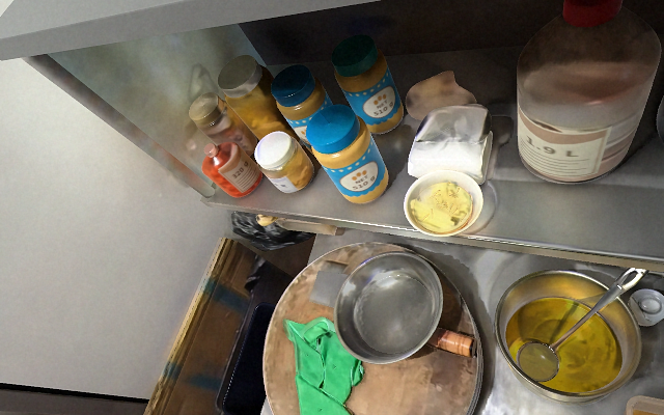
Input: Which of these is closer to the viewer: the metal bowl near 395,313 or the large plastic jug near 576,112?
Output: The large plastic jug
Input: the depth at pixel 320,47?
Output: About 882 mm
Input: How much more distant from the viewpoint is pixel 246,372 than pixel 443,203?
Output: About 555 mm
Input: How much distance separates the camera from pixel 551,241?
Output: About 557 mm
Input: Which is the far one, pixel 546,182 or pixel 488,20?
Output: Pixel 488,20
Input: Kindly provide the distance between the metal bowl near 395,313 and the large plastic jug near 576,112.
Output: About 452 mm
